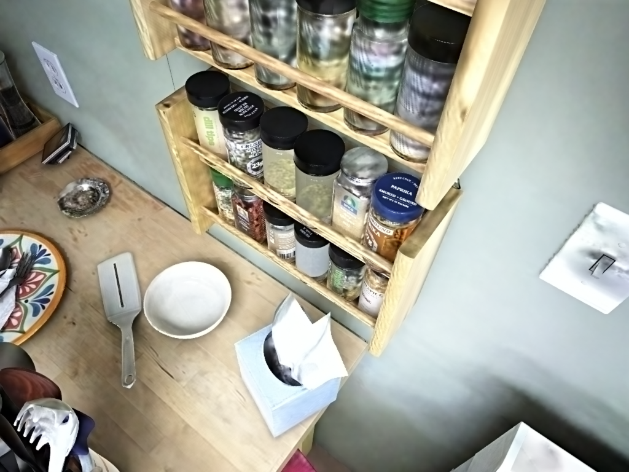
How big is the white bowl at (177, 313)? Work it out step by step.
True size ≈ 13.9 cm
Edges: (169, 336), (205, 263)
Apparent size = √((205 − 169)² + (336 − 263)²) = 81 px
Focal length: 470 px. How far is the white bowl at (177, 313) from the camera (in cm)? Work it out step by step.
Depth = focal length × true size ÷ apparent size = 470 × 13.9 ÷ 81 = 80.7 cm
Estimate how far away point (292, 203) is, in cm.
49.3
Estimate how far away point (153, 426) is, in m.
0.71
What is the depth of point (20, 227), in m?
0.92
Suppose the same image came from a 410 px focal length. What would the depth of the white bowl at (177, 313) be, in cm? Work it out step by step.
Depth = focal length × true size ÷ apparent size = 410 × 13.9 ÷ 81 = 70.4 cm
